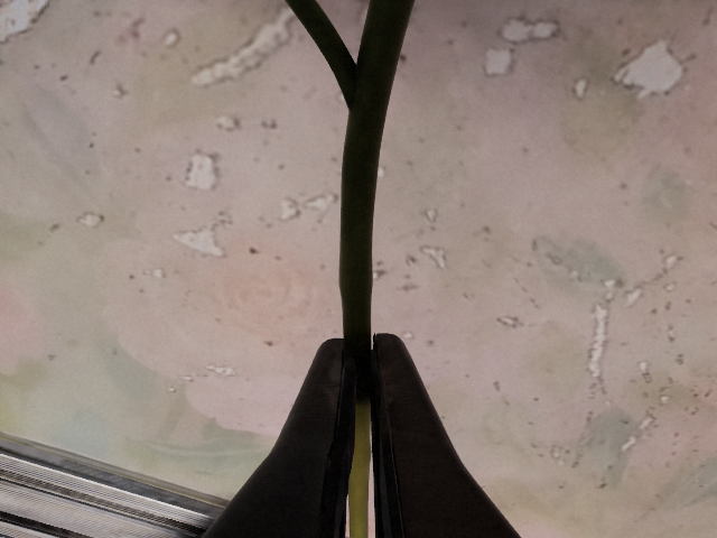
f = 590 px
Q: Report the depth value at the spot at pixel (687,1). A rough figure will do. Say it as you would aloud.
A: fifteen centimetres
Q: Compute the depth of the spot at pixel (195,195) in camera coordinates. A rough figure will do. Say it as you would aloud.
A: eighteen centimetres
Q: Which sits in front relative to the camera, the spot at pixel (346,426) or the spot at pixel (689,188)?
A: the spot at pixel (346,426)
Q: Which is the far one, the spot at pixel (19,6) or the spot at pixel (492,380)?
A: the spot at pixel (492,380)
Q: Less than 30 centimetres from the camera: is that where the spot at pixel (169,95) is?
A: yes
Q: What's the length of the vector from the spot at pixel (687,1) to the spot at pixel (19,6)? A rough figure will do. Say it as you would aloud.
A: eighteen centimetres
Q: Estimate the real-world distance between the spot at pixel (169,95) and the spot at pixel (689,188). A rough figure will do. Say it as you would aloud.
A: sixteen centimetres
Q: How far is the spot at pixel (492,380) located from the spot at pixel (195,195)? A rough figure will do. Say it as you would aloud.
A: thirteen centimetres
